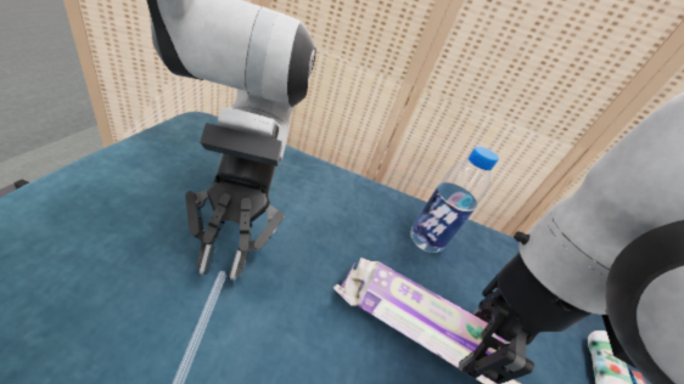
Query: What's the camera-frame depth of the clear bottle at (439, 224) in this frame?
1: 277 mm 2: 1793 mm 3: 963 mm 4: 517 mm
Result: 4
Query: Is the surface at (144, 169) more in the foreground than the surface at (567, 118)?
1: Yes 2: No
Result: 1
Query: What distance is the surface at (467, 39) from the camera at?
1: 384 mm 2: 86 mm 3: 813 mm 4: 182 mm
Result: 3
